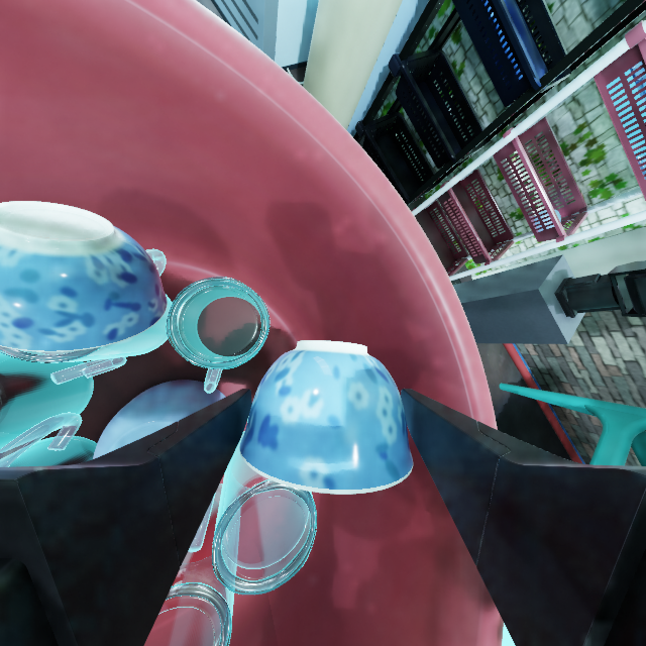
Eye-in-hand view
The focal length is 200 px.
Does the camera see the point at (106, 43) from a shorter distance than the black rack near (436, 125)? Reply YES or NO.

YES

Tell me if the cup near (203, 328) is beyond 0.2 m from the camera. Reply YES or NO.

NO

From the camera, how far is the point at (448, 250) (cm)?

I'd say 128.4 cm.

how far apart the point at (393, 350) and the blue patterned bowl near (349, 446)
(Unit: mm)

roughly 78 mm

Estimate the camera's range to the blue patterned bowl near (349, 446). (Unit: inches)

Roughly 2.7 in.

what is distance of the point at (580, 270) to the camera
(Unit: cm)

The camera is 95.0 cm from the point at (580, 270).

